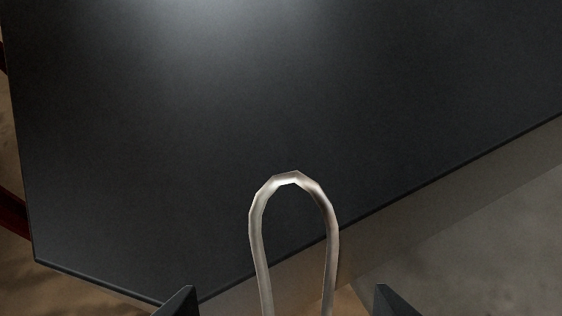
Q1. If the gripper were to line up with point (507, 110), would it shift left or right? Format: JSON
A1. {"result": "right"}

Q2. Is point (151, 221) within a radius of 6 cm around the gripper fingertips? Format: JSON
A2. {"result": false}

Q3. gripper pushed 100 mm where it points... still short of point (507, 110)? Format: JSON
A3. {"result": true}

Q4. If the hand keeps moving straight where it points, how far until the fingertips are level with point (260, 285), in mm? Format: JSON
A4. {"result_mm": 5}

